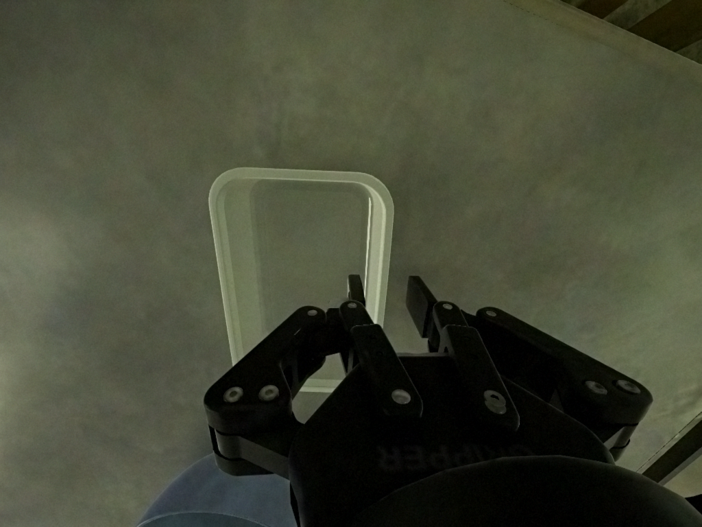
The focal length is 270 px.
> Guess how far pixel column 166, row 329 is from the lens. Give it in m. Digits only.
0.233
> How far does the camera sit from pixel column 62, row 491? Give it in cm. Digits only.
31.6
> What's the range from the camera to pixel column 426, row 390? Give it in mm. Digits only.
82
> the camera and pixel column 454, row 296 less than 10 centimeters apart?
No.
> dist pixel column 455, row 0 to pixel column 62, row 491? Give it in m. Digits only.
0.605
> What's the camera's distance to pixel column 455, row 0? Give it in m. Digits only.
0.152
